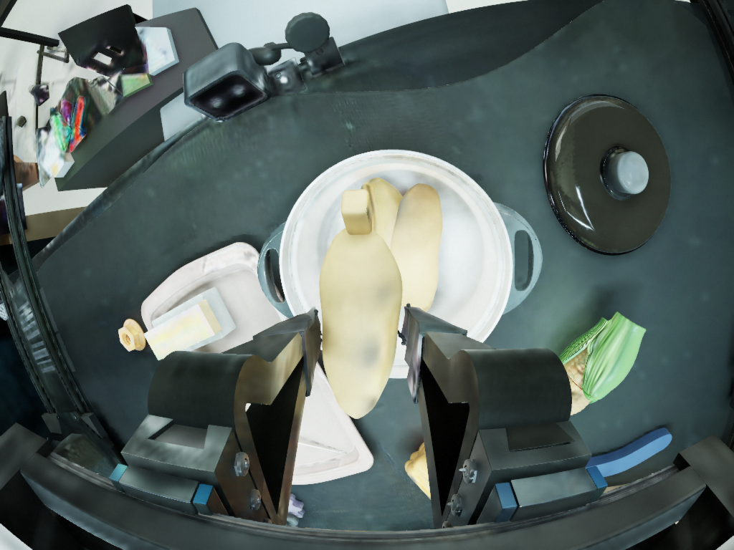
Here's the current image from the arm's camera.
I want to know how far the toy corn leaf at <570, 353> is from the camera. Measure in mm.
~186 mm
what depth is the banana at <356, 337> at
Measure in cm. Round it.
~12 cm
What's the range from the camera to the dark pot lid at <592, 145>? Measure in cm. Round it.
~16 cm
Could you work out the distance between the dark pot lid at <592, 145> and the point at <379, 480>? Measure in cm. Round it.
~32 cm
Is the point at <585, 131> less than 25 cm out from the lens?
yes
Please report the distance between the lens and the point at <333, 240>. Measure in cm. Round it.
~11 cm
